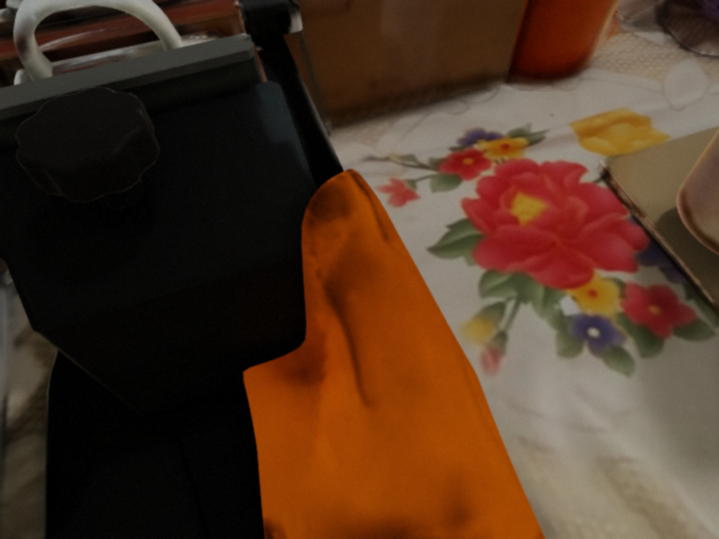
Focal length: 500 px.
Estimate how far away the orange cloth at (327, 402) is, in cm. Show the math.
True size ≈ 10.2 cm
Endpoints: (254, 434), (461, 347)
Apparent size = √((461 − 254)² + (434 − 347)²) = 225 px
Depth = focal length × true size / apparent size = 500 × 10.2 / 225 = 22.7 cm
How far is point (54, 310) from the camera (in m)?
0.182
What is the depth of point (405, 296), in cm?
19.8
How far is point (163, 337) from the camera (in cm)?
20.9
